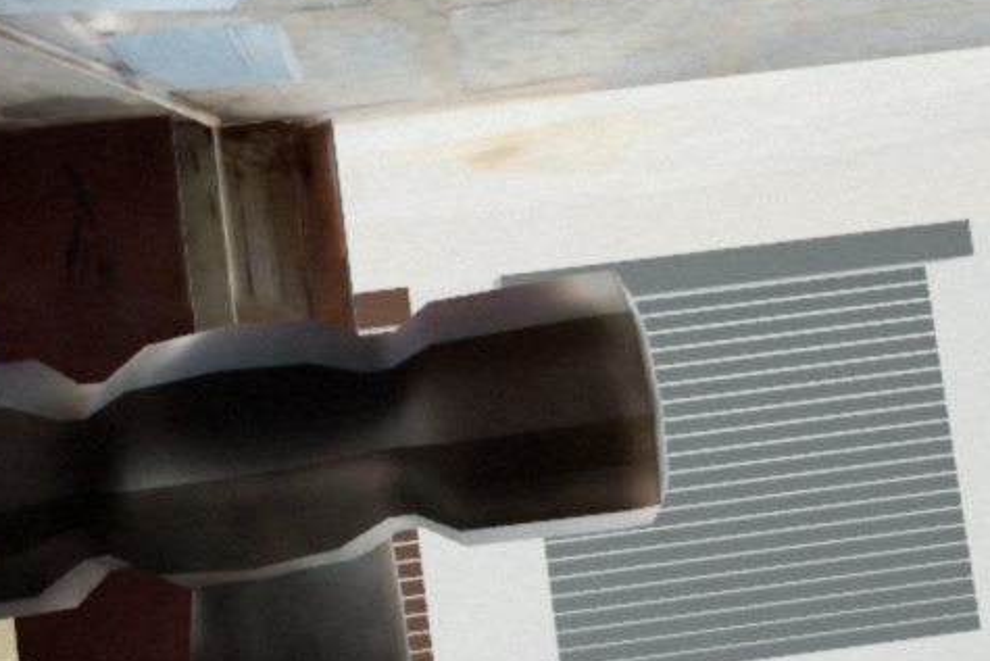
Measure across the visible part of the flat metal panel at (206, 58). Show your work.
True span ≈ 19.7 cm
Edge pixels: (121, 64), (281, 53)
Span in the image = sqrt((281 - 121)^2 + (64 - 53)^2) = 160 px
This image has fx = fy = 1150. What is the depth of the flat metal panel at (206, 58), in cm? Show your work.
Distance = focal length * true span / span in the image = 1150 * 19.7 / 160 = 141.6 cm
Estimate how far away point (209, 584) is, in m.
0.14
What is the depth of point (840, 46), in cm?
179.7
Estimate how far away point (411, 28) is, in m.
1.43
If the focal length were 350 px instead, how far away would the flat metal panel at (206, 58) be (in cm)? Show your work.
Distance = focal length * true span / span in the image = 350 * 19.7 / 160 = 43.1 cm
